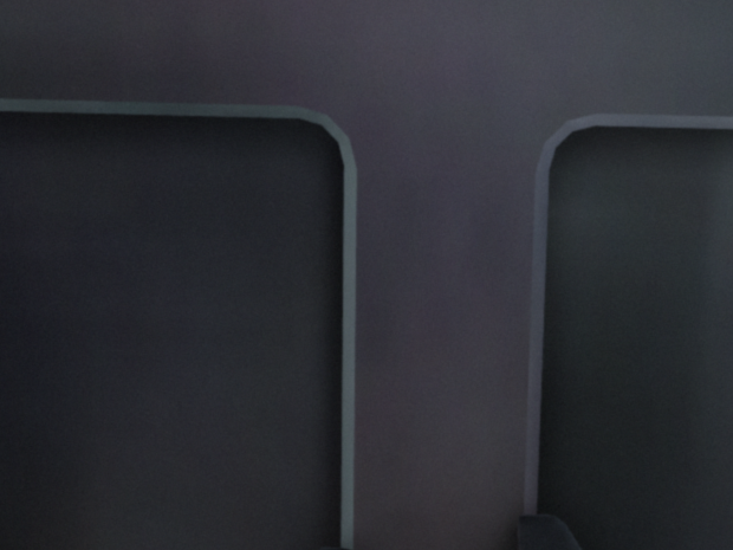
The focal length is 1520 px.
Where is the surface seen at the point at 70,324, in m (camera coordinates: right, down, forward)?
(-0.023, 0.004, 0.121)

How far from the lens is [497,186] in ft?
0.337

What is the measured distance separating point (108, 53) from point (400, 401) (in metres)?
0.031

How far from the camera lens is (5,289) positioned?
12.1 cm

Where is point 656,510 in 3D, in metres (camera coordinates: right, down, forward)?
(0.023, 0.019, 0.121)

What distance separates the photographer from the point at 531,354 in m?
0.105

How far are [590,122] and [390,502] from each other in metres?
0.030

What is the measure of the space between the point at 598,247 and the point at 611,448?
0.016m

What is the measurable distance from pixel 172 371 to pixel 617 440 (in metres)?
0.036

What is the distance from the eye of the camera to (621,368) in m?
0.119

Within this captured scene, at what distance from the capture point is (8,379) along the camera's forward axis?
123 millimetres

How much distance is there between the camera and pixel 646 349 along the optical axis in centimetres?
11.8

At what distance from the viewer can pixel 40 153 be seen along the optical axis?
118 millimetres

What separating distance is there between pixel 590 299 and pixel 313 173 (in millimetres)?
24

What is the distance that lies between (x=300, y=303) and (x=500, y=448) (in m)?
0.022

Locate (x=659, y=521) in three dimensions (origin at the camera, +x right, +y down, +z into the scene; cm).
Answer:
(2.4, 2.0, 12.1)

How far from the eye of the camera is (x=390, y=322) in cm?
10.5

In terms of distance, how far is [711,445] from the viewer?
0.393ft
